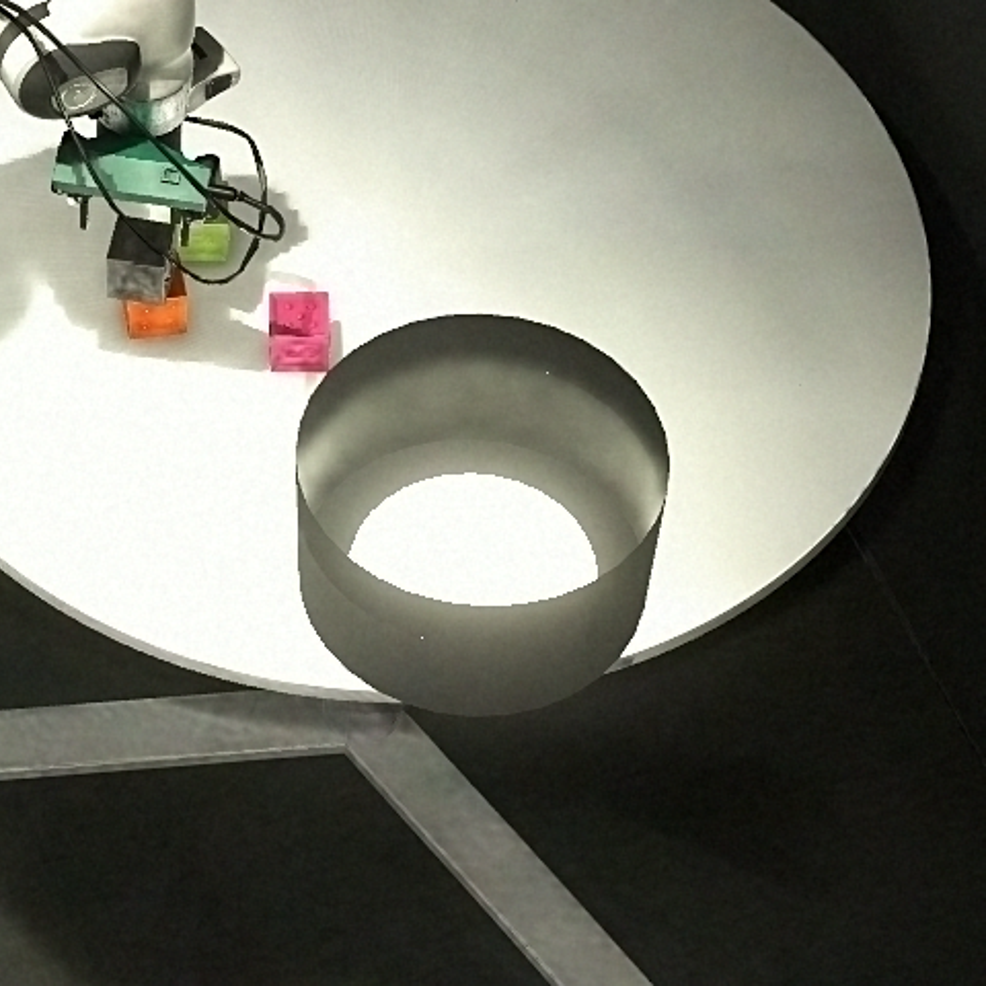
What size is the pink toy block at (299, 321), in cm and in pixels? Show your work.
True span ≈ 7.3 cm
Opposite edges: (299, 291), (299, 371)
Apparent span = 371 − 291 = 80 px
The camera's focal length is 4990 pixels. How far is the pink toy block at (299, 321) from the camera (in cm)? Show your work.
Depth = focal length × true span ÷ apparent span = 4990 × 7.3 ÷ 80 = 455.3 cm
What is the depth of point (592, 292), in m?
4.596
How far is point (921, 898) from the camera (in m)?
5.078
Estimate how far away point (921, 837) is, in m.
5.125
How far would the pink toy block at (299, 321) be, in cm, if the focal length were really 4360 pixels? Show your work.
Depth = focal length × true span ÷ apparent span = 4360 × 7.3 ÷ 80 = 397.9 cm
